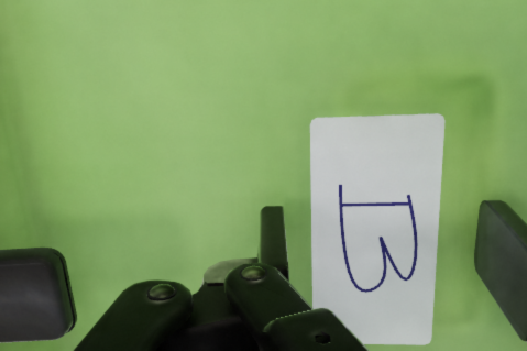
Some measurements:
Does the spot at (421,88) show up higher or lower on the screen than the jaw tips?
higher
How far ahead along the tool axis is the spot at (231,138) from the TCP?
0.4in
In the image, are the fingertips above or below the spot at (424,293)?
above
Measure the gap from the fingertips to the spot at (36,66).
4.2in
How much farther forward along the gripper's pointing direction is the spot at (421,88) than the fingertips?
0.2in
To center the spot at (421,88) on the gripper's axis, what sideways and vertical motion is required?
right by 0.4in and up by 1.6in
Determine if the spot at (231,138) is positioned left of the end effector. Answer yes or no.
yes
